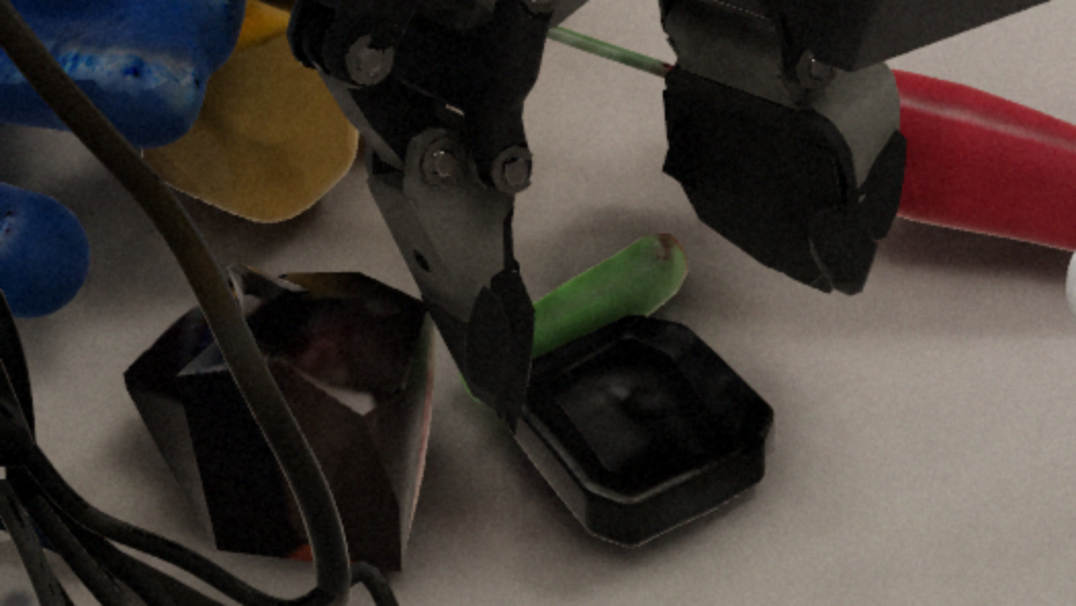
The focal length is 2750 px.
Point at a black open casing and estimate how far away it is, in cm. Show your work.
Location: (671, 424)
Edges: (542, 474), (740, 375)
Size in pixels = √((740 - 542)² + (474 - 375)²) = 221 px
Physical size ≈ 4.4 cm
Depth = focal length × physical size / size in pixels = 2750 × 4.4 / 221 = 54.8 cm
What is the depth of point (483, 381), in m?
0.492
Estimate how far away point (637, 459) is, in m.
0.529
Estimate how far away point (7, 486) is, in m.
0.435
